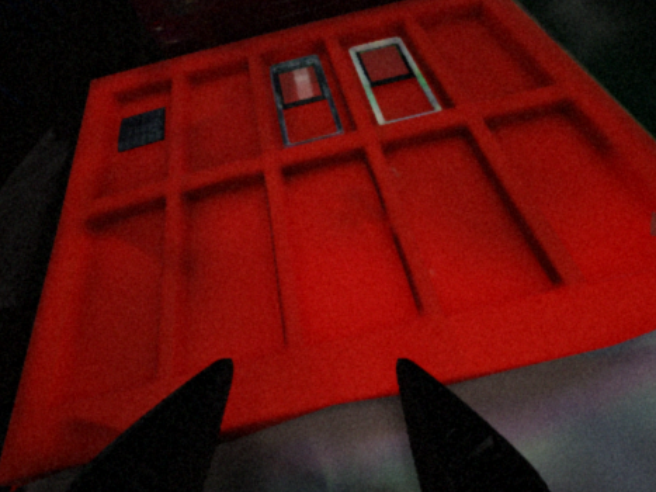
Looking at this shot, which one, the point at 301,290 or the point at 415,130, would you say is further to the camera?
the point at 415,130

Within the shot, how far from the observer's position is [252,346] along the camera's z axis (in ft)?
0.63

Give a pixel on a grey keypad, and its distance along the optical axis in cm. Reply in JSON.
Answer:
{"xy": [141, 124], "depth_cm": 30.2}

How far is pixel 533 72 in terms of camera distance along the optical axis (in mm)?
265

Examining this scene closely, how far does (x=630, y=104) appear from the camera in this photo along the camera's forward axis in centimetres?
26.0

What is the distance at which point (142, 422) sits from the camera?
0.297 feet

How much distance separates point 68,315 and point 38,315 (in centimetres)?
2.4

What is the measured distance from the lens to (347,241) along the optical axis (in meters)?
0.22

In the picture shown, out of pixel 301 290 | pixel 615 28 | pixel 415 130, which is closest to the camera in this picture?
pixel 301 290

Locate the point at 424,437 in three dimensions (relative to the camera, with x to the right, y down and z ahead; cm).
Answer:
(3.0, 5.9, 9.0)

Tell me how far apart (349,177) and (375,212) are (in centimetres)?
4.1

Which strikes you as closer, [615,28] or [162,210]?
[162,210]

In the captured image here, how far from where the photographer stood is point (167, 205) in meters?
0.23

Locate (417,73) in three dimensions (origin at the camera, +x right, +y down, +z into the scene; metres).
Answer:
(0.086, -0.167, 0.281)

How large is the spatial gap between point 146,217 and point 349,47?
0.905 feet

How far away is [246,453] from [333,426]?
0.05m

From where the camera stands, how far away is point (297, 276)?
200 mm

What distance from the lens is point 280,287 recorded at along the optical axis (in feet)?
0.63
